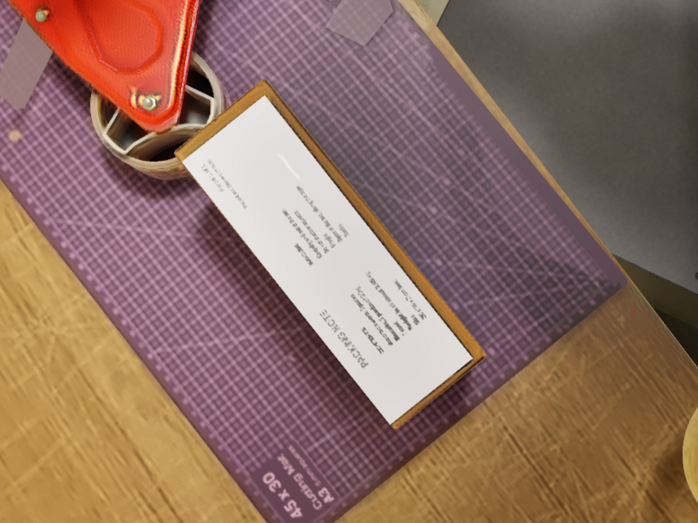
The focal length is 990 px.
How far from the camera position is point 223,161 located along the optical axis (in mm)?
567

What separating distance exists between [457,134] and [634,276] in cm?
57.6

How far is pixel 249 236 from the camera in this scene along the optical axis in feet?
1.850

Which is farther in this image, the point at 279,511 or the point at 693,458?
the point at 279,511

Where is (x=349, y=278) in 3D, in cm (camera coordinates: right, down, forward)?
(0.0, 1.0, 55.9)

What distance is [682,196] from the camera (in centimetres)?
112.2

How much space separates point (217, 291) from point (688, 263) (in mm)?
635

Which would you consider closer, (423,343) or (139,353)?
(423,343)

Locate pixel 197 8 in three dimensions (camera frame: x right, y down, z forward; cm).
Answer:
(-10.0, -16.8, 65.7)

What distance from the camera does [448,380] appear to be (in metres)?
0.553

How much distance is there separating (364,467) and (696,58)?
2.301 ft

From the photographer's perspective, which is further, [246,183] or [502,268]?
[502,268]

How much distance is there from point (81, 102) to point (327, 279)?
26.7 centimetres

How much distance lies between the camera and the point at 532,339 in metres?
0.686

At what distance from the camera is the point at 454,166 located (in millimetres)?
697

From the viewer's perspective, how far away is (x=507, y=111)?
1139 mm

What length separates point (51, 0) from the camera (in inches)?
25.69
